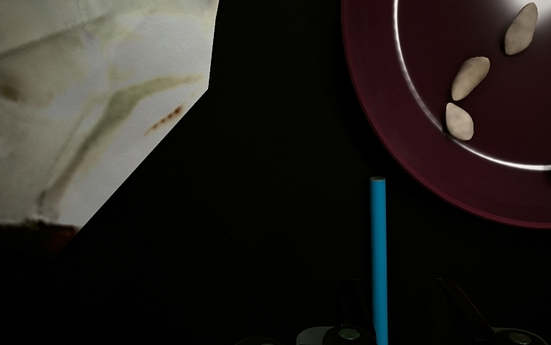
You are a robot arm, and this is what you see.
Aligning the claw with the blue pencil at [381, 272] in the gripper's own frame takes 0.011 m right and 0.021 m down.
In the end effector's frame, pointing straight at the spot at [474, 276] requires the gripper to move down.
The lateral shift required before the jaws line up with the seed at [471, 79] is 0.045 m right.
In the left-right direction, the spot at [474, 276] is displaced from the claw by 0.058 m right.
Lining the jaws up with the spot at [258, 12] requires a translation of 0.046 m left and 0.097 m up.
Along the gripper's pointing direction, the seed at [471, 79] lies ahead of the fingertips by 0.078 m.
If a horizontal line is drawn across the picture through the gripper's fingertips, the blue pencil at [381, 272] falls above it.
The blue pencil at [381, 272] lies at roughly 0.251 m from the camera.
